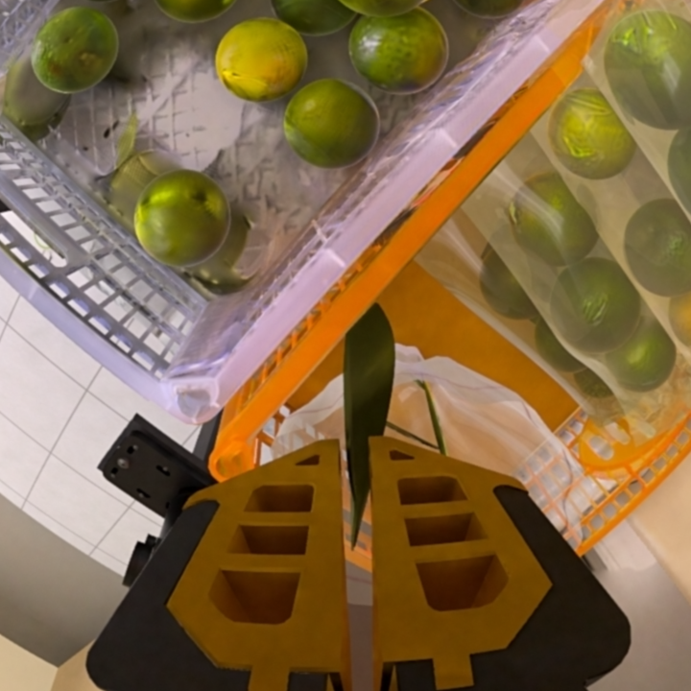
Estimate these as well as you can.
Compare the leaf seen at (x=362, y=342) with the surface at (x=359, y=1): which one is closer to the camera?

leaf seen at (x=362, y=342)

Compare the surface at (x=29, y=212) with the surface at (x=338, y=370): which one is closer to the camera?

surface at (x=29, y=212)

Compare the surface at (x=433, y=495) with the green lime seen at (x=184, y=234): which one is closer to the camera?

surface at (x=433, y=495)

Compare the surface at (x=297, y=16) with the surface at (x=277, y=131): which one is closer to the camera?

surface at (x=297, y=16)

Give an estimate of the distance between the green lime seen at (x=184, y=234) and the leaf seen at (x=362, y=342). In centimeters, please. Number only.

17.1

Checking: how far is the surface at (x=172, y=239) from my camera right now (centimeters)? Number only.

22.4

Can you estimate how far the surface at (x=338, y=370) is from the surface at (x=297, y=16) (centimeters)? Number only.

25.4

